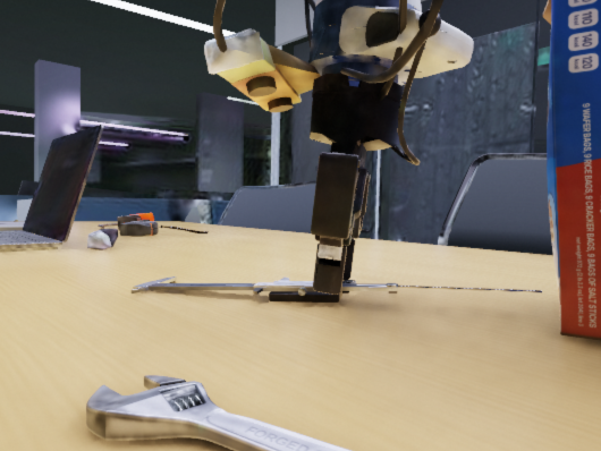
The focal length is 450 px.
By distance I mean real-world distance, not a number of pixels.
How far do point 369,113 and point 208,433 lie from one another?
25.3cm

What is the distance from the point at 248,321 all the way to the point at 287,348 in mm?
64

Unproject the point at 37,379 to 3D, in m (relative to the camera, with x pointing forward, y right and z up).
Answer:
(0.207, -0.122, -0.071)

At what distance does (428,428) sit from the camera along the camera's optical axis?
169 mm

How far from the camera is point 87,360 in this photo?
0.761 feet

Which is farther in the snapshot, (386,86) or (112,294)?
(112,294)

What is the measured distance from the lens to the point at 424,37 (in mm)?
201

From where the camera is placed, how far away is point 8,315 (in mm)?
317

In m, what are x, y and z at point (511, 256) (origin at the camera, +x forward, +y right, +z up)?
(0.764, 0.363, -0.053)

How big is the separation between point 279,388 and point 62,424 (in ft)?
0.285

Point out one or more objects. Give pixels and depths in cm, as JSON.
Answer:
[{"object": "laptop", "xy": [44, 222], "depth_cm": 84.3}, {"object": "silver adjustable wrench", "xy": [285, 448], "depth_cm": 14.1}, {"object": "silver caliper", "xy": [295, 288], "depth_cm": 37.8}]

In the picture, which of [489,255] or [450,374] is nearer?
[450,374]

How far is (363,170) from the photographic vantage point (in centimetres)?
35.2

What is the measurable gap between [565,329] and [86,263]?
535 mm

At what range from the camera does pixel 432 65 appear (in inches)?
12.66

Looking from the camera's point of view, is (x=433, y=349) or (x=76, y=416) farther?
(x=433, y=349)

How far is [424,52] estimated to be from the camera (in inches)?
11.77

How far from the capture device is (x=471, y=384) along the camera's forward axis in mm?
211
